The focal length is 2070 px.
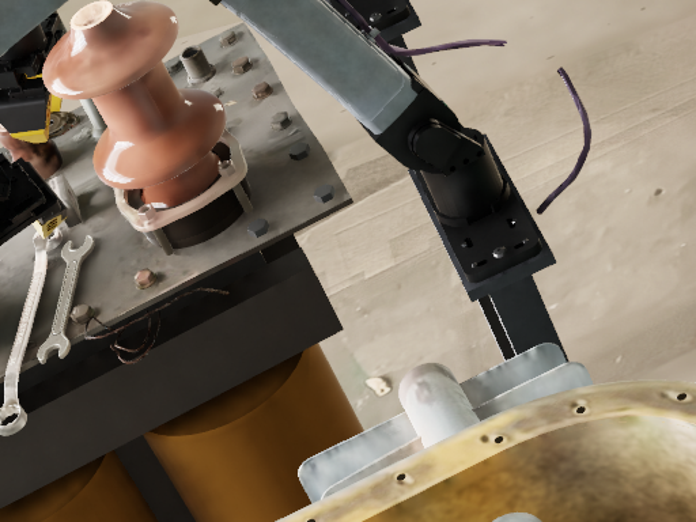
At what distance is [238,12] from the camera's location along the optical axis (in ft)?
5.351

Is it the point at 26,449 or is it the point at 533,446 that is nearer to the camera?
the point at 533,446

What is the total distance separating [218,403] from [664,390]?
0.799m

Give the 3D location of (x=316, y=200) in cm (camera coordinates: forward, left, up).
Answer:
(194.3, 3.0, 5.7)

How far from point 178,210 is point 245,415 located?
299mm

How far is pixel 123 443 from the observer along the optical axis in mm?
2142

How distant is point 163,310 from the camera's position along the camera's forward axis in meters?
2.122

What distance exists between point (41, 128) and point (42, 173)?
168 millimetres

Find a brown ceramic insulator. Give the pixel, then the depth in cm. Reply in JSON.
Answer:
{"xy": [150, 135], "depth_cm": 190.6}

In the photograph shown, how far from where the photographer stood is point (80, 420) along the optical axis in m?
2.112

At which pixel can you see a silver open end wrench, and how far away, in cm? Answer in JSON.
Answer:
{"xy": [74, 268], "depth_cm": 200.4}

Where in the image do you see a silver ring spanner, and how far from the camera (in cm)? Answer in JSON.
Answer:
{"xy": [18, 352], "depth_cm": 192.5}

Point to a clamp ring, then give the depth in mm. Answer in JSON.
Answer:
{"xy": [159, 230], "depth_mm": 1953}

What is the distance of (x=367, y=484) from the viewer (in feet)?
4.927

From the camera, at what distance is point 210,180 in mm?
1958

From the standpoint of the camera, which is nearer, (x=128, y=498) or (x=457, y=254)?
(x=457, y=254)

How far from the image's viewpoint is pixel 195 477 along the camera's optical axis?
219.4 centimetres

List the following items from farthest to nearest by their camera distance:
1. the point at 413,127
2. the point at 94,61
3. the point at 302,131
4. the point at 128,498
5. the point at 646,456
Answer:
the point at 128,498, the point at 302,131, the point at 94,61, the point at 413,127, the point at 646,456

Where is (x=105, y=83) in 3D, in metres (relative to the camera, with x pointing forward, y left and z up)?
(1.836, 0.216, 0.158)

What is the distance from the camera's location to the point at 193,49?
219.8 centimetres

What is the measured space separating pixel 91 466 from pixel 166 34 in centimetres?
53.2
